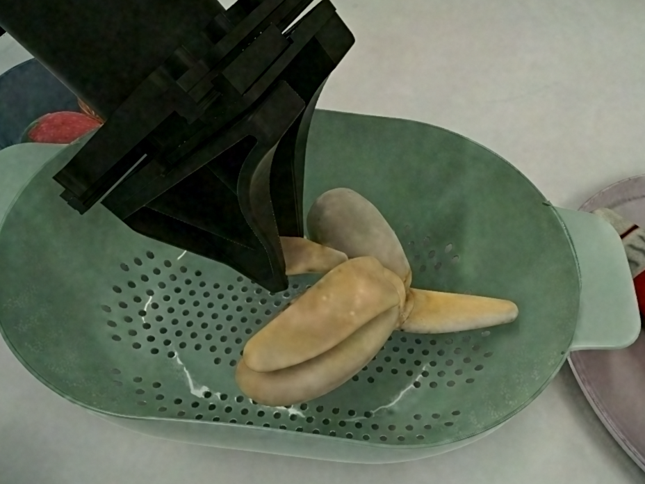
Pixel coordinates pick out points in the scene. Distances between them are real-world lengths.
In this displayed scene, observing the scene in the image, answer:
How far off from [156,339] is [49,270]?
0.236 ft

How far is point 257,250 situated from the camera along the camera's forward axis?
0.22 metres

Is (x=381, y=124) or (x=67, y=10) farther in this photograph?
(x=381, y=124)

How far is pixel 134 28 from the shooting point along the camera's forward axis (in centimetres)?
15.1

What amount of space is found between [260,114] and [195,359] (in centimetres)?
20.2

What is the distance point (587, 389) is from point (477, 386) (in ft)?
0.22

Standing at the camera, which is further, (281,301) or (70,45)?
(281,301)

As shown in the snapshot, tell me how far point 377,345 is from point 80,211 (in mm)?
127

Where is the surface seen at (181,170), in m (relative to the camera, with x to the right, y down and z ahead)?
(-0.045, -0.023, 0.165)

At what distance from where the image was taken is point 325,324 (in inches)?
7.76

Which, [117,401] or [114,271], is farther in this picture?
[114,271]

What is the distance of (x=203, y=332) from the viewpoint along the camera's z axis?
0.31 m

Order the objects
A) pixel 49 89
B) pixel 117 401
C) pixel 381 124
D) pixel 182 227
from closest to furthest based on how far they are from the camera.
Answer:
pixel 182 227, pixel 117 401, pixel 381 124, pixel 49 89

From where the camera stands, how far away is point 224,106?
0.14 meters

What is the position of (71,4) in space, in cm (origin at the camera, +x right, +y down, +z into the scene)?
(-6.9, -6.6, 14.6)

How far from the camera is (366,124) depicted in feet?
0.94

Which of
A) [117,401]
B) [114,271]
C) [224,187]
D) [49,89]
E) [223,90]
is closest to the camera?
[223,90]

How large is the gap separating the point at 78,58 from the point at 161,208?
0.06 meters

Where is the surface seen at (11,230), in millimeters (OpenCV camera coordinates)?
(-140, -5, 240)

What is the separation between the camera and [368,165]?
311mm

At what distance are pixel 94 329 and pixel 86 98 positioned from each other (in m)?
0.15

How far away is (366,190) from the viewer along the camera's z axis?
0.33m

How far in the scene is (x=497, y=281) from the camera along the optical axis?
28.9 centimetres
